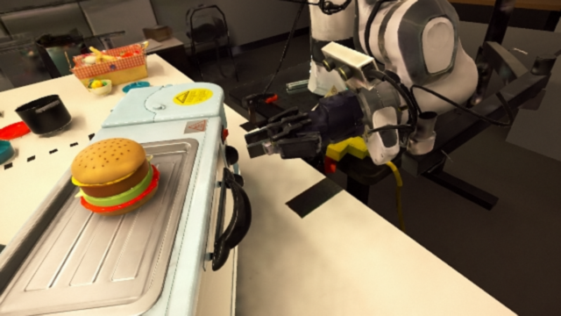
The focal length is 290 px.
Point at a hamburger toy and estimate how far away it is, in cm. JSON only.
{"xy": [114, 173], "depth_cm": 26.8}
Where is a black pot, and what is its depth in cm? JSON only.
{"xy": [46, 122], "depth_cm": 82.6}
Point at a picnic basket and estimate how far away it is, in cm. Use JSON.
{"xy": [131, 67], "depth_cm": 113.1}
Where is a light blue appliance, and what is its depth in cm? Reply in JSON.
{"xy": [190, 116], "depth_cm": 42.9}
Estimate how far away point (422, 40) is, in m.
0.37
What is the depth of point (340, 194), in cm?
56.3
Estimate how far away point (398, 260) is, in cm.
44.0
